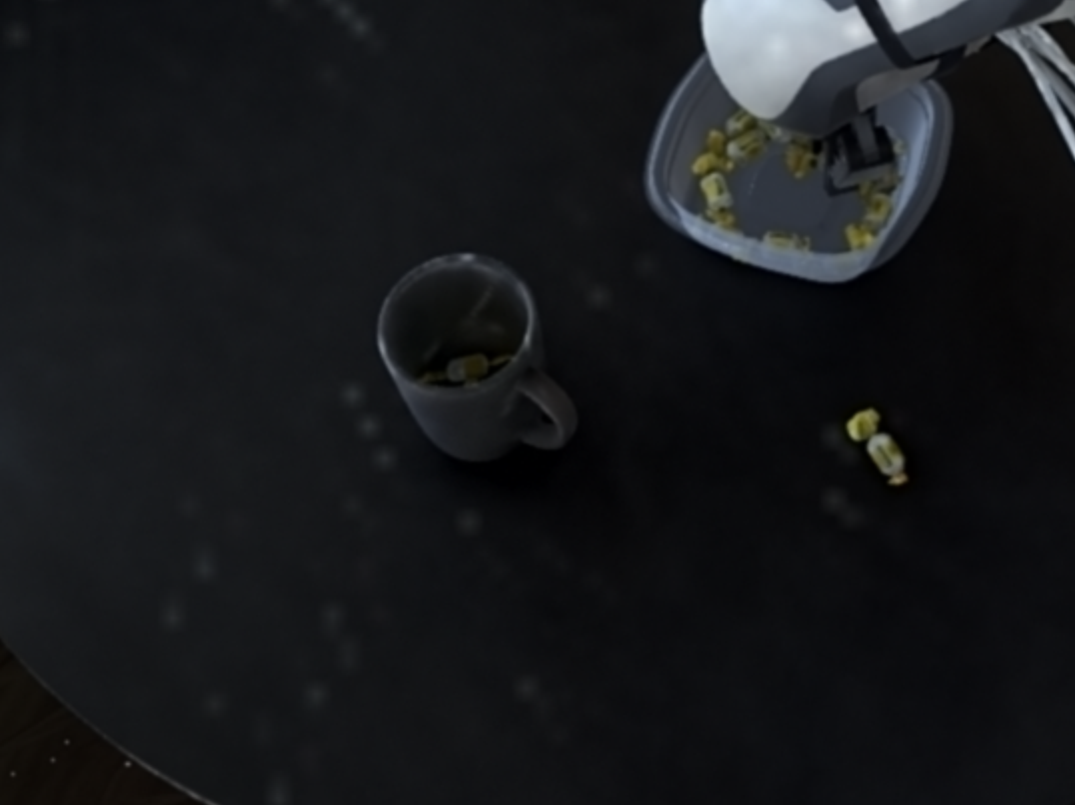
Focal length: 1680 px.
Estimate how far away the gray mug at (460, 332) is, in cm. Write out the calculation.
Physical span ≈ 12.3 cm
Opposite edges: (433, 259), (505, 455)
Span in the image = √((505 − 433)² + (455 − 259)²) = 209 px
Depth = focal length × physical span / span in the image = 1680 × 12.3 / 209 = 98.9 cm
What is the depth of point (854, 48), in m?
0.695
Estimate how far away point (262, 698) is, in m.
0.943
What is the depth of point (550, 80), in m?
1.158
